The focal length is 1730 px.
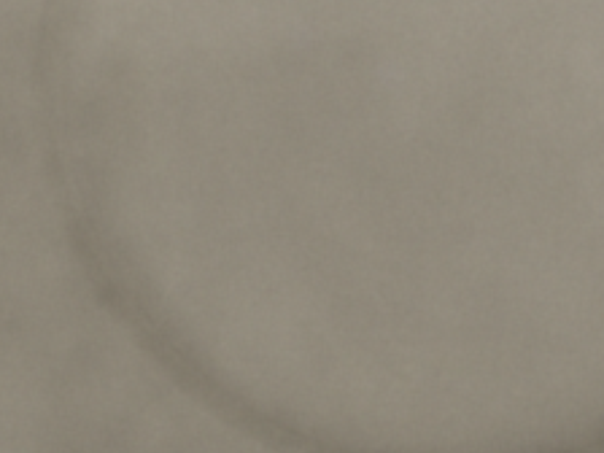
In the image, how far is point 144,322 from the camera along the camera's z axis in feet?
1.16

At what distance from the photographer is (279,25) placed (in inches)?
15.13

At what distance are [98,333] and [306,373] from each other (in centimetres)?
4.5

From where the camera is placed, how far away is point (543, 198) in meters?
0.38

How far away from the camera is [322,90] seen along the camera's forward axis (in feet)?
1.25

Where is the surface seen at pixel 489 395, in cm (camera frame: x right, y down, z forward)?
(3.9, 3.5, 36.2)

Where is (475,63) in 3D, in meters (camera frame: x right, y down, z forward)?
(0.039, -0.036, 0.389)

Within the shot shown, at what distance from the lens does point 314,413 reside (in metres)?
0.35

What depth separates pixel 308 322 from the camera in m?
0.36

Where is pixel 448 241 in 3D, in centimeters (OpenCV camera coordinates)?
(3.1, 0.3, 37.3)

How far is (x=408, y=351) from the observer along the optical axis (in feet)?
1.19

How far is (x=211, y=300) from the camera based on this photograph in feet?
1.18

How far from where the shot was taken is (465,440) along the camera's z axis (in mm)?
358
